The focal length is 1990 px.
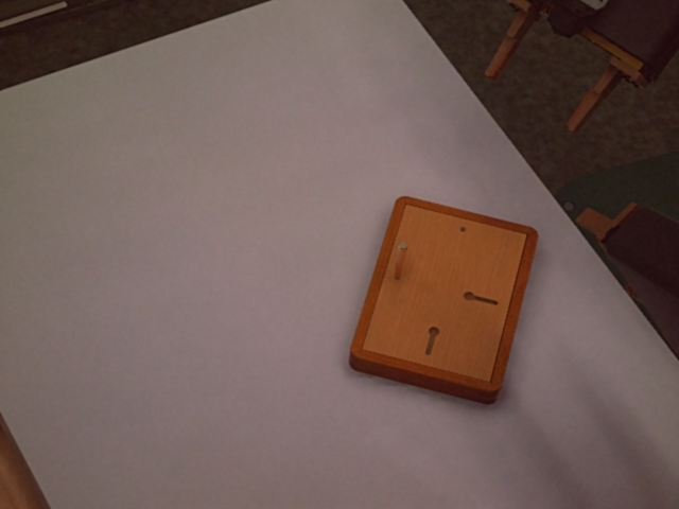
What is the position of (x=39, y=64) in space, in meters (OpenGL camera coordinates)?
(-0.382, 0.243, -2.534)

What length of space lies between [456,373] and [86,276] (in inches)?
12.11

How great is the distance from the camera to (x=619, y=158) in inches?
99.11

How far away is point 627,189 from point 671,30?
0.668 metres

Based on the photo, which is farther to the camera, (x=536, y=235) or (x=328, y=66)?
(x=328, y=66)

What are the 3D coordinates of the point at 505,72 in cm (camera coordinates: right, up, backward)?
(21.6, 23.7, -259.2)

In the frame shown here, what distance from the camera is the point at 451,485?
150.3 cm

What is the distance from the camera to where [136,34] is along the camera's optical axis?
257.9 cm

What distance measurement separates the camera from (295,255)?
1.624 metres

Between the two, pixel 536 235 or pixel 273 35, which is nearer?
pixel 536 235

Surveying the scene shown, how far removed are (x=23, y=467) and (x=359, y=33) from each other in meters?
0.523

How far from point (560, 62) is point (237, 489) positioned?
4.134 ft

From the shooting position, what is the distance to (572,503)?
4.927 ft

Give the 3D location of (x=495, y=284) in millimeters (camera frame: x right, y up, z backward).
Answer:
(126, -24, -1595)

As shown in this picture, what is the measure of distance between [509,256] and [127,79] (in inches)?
14.72

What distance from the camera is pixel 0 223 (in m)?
1.619

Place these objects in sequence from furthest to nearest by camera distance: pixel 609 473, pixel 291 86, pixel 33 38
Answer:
pixel 33 38, pixel 291 86, pixel 609 473

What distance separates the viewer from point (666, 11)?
4.979 feet

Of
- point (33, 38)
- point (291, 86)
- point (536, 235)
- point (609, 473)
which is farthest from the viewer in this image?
point (33, 38)

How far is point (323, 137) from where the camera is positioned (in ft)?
5.590

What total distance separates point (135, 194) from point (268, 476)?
11.44 inches

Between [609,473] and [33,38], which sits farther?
[33,38]

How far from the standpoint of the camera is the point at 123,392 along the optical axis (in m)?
1.529
